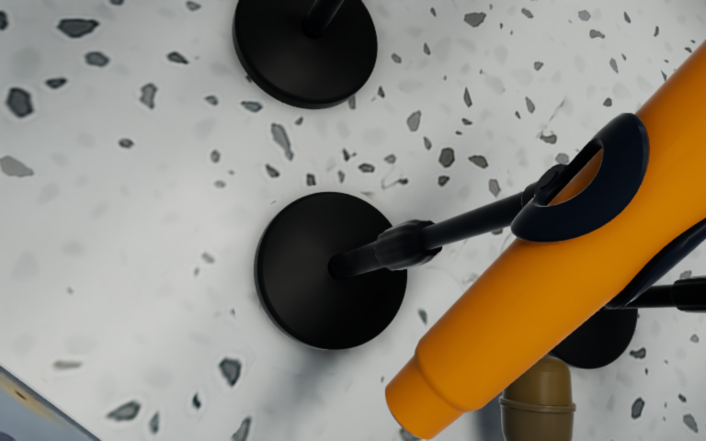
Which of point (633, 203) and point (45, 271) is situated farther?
point (45, 271)

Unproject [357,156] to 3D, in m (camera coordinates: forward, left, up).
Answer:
(0.462, -0.003, 0.049)

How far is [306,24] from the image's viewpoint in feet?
1.424

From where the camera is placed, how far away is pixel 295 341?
0.418 m

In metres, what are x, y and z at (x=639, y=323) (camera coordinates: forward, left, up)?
(0.531, -0.255, -0.092)

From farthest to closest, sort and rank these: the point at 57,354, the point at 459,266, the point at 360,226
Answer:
the point at 459,266
the point at 360,226
the point at 57,354

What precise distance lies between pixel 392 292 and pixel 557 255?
27.2 cm

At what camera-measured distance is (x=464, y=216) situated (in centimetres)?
25.9

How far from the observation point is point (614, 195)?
15.5 centimetres

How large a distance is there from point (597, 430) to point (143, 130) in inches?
16.78

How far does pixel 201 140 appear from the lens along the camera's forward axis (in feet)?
1.381

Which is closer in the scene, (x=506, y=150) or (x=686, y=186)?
(x=686, y=186)

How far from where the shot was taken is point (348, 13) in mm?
463

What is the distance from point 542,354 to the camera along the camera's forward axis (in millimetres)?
177

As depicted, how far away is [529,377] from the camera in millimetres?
394

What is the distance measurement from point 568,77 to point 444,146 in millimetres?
158

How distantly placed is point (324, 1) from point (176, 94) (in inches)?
4.80
